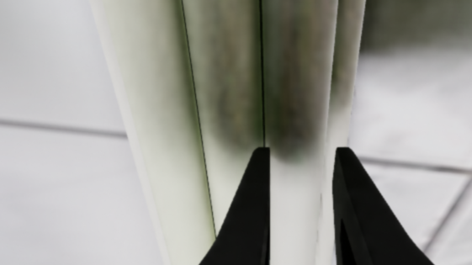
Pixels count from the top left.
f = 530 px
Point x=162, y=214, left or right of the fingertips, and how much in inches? Left 1.4 inches
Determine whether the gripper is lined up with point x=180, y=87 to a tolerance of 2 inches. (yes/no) Yes
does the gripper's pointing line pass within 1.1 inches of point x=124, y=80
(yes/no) No
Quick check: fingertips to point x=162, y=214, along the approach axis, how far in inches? Approx. 0.2 inches
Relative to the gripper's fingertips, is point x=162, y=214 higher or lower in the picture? Lower
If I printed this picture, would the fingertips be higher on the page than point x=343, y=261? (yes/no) Yes
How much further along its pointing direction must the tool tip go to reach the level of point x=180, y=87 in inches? Approx. 0.2 inches
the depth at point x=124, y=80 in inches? Approx. 4.4 inches
